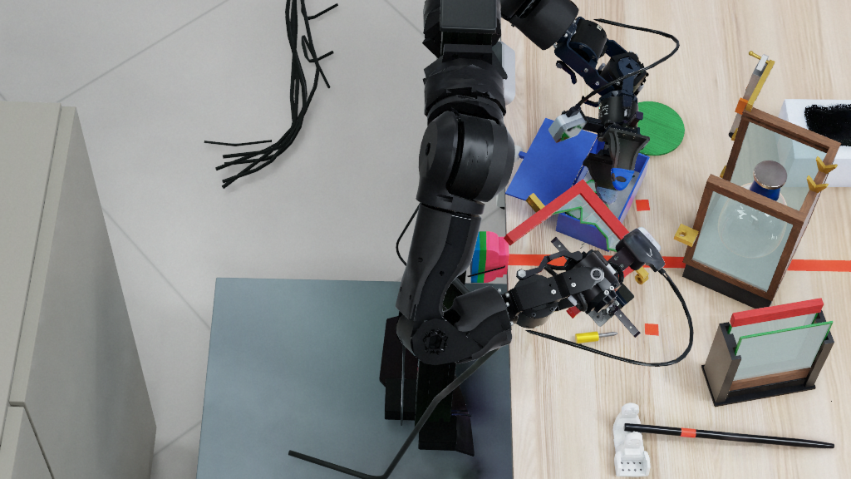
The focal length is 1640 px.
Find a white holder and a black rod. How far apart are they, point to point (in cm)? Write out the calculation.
White holder: pixel (630, 463), depth ≈ 225.7 cm
Black rod: pixel (639, 427), depth ≈ 225.3 cm
Offset across the image ≈ 5.1 cm
Depth offset = 225.7 - 225.3 = 0.4 cm
Straight-line distance = √(offset across the image² + depth offset²) = √(5.1² + 0.4²) = 5.1 cm
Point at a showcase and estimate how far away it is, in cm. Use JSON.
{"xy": [751, 255], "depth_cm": 230.1}
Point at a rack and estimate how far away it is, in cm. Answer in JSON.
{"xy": [718, 366], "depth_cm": 226.9}
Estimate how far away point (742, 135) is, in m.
2.332
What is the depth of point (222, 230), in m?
3.307
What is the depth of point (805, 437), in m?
2.291
